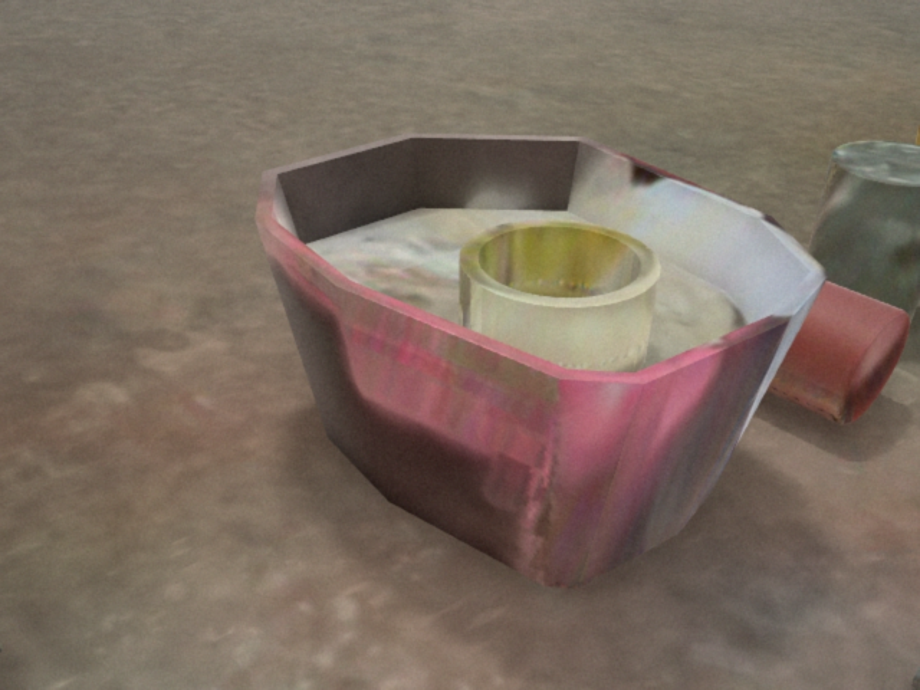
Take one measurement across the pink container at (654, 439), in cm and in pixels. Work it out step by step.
Physical size ≈ 20.6 cm
Edge pixels: (260, 185), (737, 444)
Size in pixels = √((737 - 260)² + (444 - 185)²) = 543 px
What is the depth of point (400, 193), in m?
0.483
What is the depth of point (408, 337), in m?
0.349
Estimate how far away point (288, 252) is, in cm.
38.6
